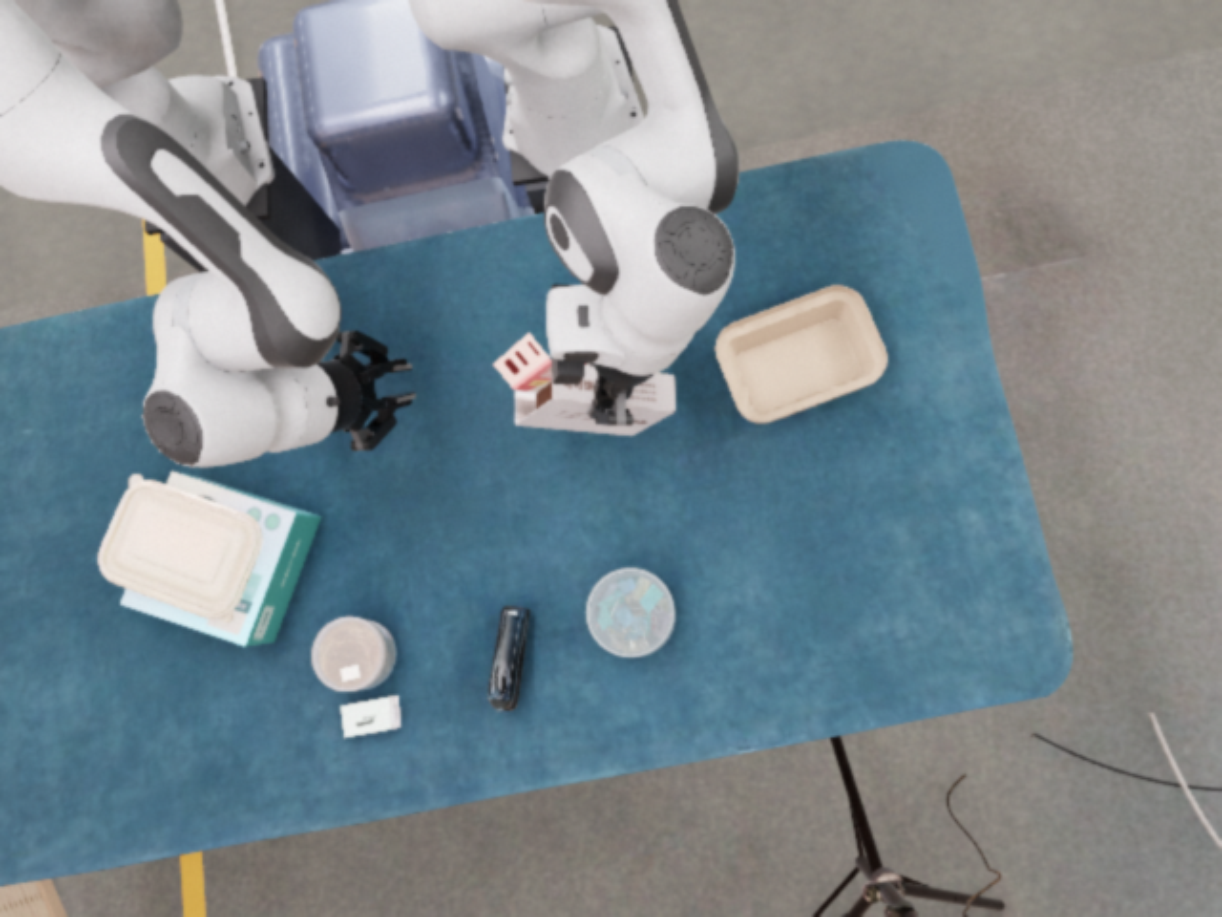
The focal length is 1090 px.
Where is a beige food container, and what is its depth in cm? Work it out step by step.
Pixel: (818, 352)
Opposite edges: (726, 382), (874, 326)
Apparent size = √((874 - 726)² + (382 - 326)²) = 158 px
Physical size ≈ 18.7 cm
Distance = focal length × physical size / apparent size = 1090 × 18.7 / 158 = 129.0 cm
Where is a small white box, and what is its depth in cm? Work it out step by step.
Pixel: (388, 717)
Opposite edges: (341, 721), (398, 711)
Apparent size = √((398 - 341)² + (721 - 711)²) = 58 px
Physical size ≈ 6.8 cm
Distance = focal length × physical size / apparent size = 1090 × 6.8 / 58 = 127.8 cm
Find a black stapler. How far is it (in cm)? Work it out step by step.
Pixel: (508, 625)
Opposite edges: (501, 710), (514, 606)
Apparent size = √((514 - 501)² + (710 - 606)²) = 105 px
Physical size ≈ 12.0 cm
Distance = focal length × physical size / apparent size = 1090 × 12.0 / 105 = 124.6 cm
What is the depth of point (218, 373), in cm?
100.0
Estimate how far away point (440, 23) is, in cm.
108.0
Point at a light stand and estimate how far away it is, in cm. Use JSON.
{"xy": [877, 887], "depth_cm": 145.2}
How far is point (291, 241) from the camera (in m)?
1.567
